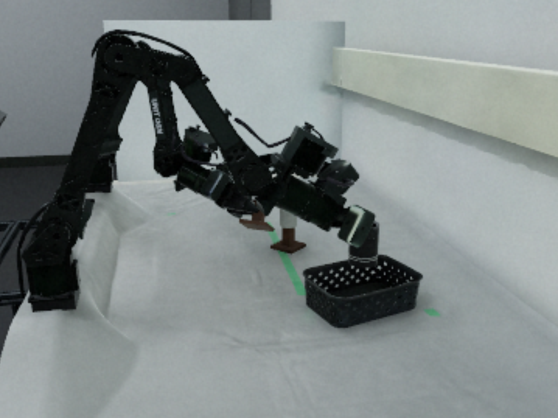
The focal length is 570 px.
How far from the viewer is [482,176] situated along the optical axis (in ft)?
3.766

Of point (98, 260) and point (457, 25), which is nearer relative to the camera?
point (98, 260)

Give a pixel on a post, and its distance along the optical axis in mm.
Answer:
(257, 222), 1170 mm

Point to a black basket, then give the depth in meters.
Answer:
[339, 303], 0.949 meters

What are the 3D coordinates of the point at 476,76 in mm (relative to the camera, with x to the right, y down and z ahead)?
(371, -248, 1072)

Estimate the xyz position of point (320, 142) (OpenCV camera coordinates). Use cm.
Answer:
(6.4, -10.1, 86.5)

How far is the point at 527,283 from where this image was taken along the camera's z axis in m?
1.024

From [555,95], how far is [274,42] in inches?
46.01

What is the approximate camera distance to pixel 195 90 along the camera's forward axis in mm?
807

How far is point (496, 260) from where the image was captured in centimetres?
111.7

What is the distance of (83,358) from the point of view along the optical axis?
80.0cm

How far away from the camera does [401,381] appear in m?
0.822

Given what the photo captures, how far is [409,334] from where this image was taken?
947 mm

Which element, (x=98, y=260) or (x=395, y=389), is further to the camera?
(x=98, y=260)

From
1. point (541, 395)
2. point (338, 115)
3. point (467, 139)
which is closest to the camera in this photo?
point (541, 395)

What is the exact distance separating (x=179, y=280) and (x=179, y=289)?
0.143 feet

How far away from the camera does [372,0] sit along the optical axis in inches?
65.73

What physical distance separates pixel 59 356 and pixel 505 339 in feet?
2.256

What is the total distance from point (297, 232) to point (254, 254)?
0.176 metres
